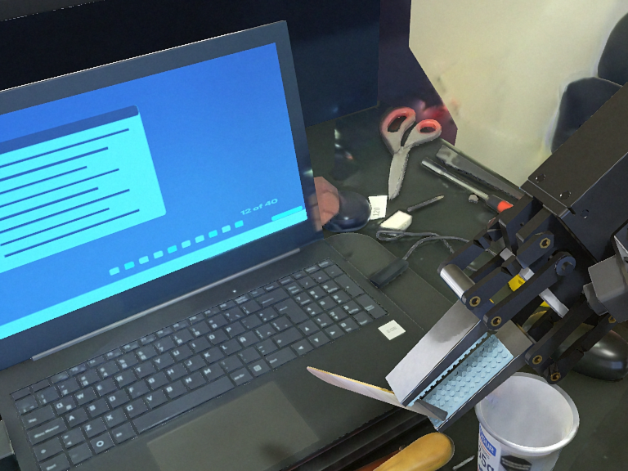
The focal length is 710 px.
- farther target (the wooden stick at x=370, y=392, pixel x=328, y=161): Pixel x=328, y=161
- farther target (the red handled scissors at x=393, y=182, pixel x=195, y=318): The red handled scissors at x=393, y=182
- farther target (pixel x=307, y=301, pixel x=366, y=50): Pixel x=366, y=50
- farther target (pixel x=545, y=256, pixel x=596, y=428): Pixel x=596, y=428
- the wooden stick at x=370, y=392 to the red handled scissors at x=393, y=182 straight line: 54.4 cm
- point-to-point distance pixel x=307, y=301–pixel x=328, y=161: 33.6 cm
